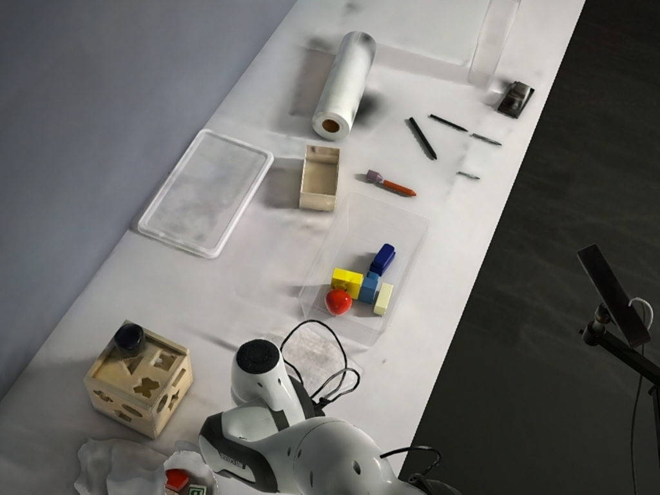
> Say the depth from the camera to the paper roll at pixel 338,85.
2.00 metres.
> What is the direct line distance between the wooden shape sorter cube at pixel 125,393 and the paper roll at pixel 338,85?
0.95 metres.
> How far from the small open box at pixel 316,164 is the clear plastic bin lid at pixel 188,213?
0.34 metres.
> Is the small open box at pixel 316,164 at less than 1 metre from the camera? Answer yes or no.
No.
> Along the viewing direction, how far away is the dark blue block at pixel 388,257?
1.78 metres.
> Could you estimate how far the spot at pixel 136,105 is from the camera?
1.62 metres.
